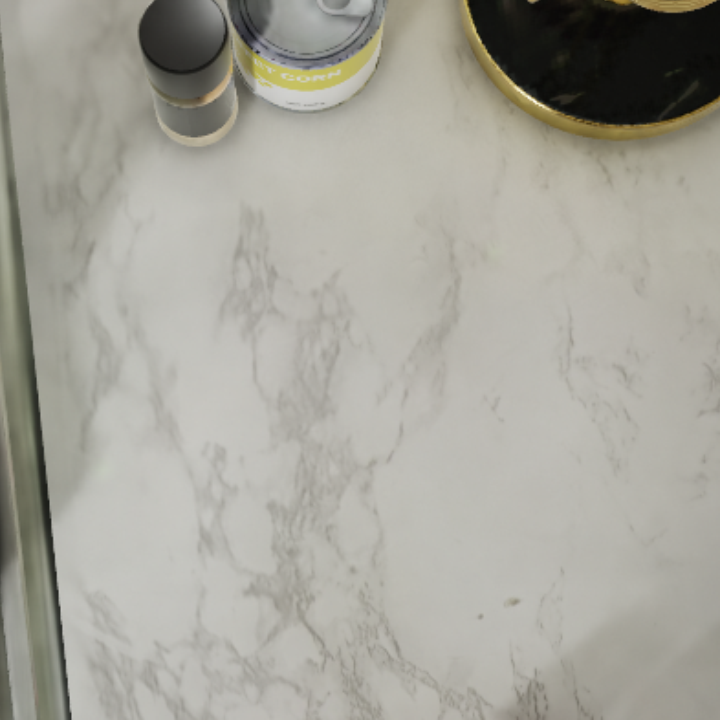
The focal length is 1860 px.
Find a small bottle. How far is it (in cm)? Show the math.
Position in the image: (176, 114)
Edges: (157, 115), (236, 95)
Span in pixels = sqrt((236 - 157)^2 + (115 - 95)^2) = 81 px
Physical span: about 3.8 cm
Depth = focal length * physical span / span in pixels = 1860 * 3.8 / 81 = 87.3 cm
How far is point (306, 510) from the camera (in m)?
0.878
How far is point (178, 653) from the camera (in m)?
0.871
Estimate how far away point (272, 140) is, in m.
0.910
